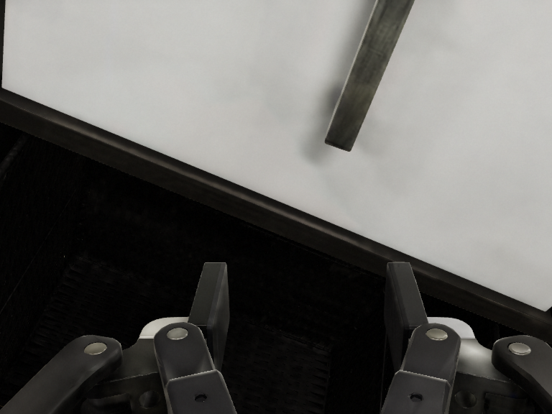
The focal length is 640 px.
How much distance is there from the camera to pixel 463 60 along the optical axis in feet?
0.89

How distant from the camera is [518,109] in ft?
0.92

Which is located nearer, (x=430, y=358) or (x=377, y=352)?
(x=430, y=358)

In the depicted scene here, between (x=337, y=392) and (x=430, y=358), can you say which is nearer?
(x=430, y=358)

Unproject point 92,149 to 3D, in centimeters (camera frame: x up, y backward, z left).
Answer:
(3.0, -34.3, 9.8)

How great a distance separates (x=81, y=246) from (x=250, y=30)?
464 millimetres

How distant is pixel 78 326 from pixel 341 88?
17.82 inches

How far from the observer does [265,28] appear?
28.1cm

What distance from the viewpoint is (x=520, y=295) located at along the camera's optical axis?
0.36m

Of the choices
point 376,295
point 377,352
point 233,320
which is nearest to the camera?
point 377,352

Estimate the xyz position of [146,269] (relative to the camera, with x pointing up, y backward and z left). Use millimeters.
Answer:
(-67, -690, 138)

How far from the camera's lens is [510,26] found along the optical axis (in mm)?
256

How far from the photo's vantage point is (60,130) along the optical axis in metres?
0.34

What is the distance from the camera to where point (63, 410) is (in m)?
0.14

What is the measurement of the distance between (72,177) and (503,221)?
1.195 ft

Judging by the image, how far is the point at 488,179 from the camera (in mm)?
311

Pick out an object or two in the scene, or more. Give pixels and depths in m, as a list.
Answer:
- black bin [172,247]: 0.656 m

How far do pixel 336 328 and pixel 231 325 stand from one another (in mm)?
116
